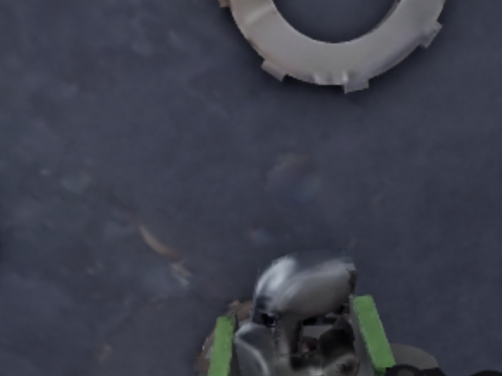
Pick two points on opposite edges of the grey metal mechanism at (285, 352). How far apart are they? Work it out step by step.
Actual size: about 3.9 cm
Edge pixels: (237, 353), (354, 351)
Size in pixels = sqrt((354 - 237)^2 + (353 - 351)^2) = 117 px
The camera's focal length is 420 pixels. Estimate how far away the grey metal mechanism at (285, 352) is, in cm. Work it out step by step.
Distance from the camera = focal length * actual size / size in pixels = 420 * 3.9 / 117 = 14.0 cm
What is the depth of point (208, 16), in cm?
19.3
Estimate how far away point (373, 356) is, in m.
0.124
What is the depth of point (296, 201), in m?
0.224
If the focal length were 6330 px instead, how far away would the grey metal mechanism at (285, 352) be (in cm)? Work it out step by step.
Distance from the camera = focal length * actual size / size in pixels = 6330 * 3.9 / 117 = 211.0 cm
